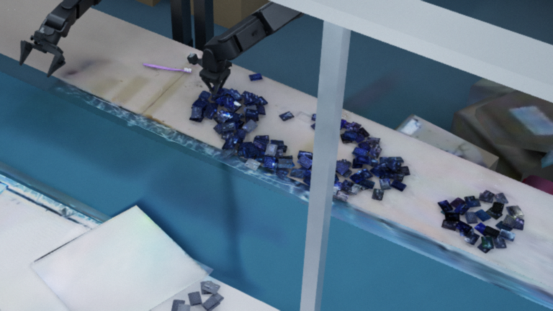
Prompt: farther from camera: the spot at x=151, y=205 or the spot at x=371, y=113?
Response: The spot at x=371, y=113

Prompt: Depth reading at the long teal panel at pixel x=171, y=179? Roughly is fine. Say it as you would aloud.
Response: Two hundred eighty-five centimetres

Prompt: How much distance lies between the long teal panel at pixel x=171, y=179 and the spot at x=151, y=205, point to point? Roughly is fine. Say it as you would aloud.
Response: Twelve centimetres

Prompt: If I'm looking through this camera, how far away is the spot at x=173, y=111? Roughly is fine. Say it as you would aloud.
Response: Three hundred six centimetres

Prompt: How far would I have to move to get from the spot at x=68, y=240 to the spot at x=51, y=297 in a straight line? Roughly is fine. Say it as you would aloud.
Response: Twenty centimetres

